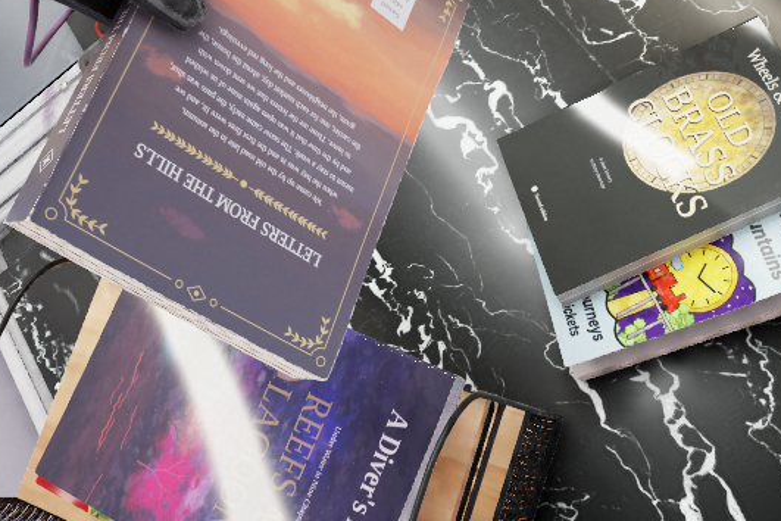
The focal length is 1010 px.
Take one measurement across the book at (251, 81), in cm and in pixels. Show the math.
Physical size ≈ 14.8 cm
Edges: (117, 10), (407, 164)
Size in pixels = √((407 − 117)² + (164 − 10)²) = 328 px
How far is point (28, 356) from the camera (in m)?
0.92
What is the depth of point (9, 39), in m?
1.01
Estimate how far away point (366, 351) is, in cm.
55.3
